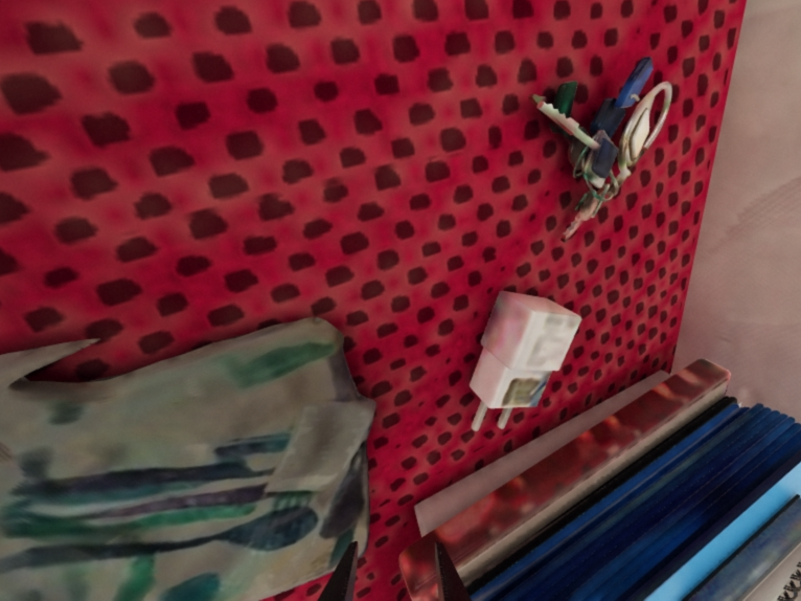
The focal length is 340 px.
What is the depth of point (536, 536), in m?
0.17
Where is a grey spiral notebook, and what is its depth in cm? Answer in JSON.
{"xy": [773, 552], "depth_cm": 16.5}
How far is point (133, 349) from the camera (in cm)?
10.5
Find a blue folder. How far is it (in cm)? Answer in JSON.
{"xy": [744, 516], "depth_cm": 16.0}
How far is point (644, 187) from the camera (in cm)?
17.7
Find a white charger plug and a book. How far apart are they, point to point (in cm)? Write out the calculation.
White charger plug: at (510, 365), depth ≈ 14.4 cm
Book: at (559, 464), depth ≈ 18.1 cm
Gap in the image plane ≈ 7.5 cm
Depth gap = 18.1 - 14.4 = 3.7 cm
Total distance = sqrt(gap in the image plane^2 + depth gap^2) = sqrt(7.5^2 + 3.7^2) = 8.4 cm
